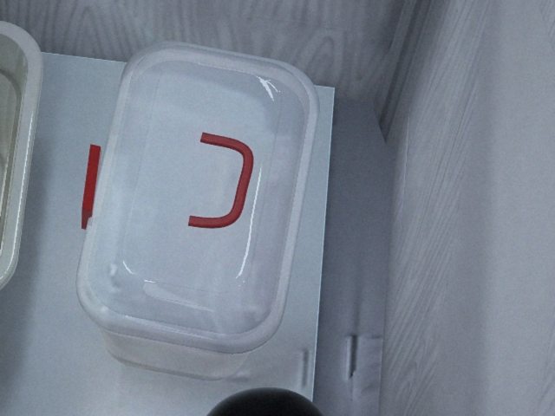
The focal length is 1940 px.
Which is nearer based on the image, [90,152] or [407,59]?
[90,152]

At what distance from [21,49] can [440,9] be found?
0.322m

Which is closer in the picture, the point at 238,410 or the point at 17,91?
the point at 238,410

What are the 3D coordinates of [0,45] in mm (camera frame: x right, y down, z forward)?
(-212, -124, 1486)

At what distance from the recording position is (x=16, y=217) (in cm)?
140.7

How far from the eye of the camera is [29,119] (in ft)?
4.734

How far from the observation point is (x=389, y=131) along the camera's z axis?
167.9 cm

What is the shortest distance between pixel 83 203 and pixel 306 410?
22.7cm

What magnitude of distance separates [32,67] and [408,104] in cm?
34.0

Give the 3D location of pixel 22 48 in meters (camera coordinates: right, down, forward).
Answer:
(-0.192, -0.120, 1.469)

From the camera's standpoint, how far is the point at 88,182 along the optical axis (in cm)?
144.9

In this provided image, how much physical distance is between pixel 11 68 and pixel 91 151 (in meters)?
0.103

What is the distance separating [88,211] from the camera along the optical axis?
1445mm

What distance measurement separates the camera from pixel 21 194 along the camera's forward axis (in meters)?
1.416

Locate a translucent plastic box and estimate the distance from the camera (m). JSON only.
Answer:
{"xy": [202, 142], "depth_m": 1.464}

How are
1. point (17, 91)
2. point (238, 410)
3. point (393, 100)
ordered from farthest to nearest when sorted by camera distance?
point (393, 100), point (17, 91), point (238, 410)

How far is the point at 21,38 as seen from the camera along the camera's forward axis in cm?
147.2

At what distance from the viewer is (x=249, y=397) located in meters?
1.394
